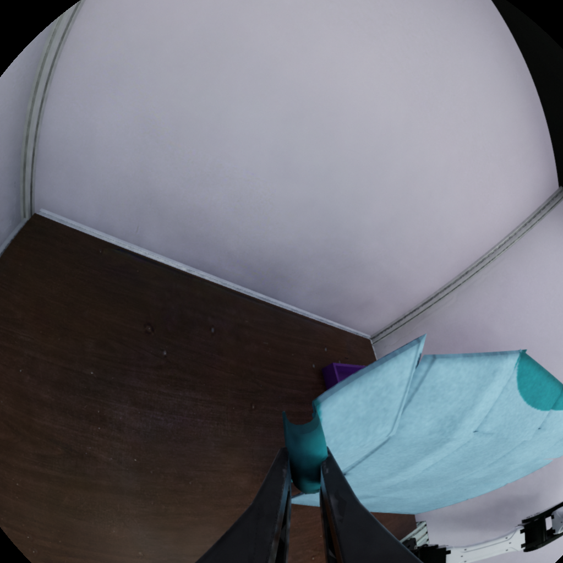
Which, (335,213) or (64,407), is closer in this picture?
(64,407)

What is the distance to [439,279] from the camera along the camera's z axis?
2.421 ft

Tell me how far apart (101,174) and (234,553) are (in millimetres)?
588

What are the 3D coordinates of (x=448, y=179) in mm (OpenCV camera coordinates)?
(382, -248, 472)

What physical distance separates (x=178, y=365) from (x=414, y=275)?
2.258ft

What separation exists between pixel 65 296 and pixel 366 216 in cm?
64.8

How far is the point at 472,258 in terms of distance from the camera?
0.67 metres

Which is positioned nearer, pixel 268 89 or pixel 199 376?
pixel 268 89

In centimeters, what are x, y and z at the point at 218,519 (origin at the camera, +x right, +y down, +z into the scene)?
(-10.9, 37.6, 27.1)

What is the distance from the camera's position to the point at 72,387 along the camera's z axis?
27.9 centimetres

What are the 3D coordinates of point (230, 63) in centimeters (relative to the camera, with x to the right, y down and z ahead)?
(-8.5, -35.4, 30.1)

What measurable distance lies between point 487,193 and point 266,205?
1.901ft

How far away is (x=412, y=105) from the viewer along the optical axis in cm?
35.8

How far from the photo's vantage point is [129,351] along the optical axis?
0.38 m

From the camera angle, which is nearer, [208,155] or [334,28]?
[334,28]

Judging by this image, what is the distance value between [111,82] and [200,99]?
0.568ft

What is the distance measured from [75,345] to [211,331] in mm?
282

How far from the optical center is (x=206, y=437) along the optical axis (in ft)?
1.20

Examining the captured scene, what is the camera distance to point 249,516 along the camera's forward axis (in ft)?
0.14

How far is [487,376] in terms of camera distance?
0.10m

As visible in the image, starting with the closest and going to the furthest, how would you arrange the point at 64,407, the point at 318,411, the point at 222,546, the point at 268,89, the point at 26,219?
the point at 222,546 → the point at 318,411 → the point at 64,407 → the point at 268,89 → the point at 26,219

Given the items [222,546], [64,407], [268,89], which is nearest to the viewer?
[222,546]

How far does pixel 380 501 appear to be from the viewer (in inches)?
9.47
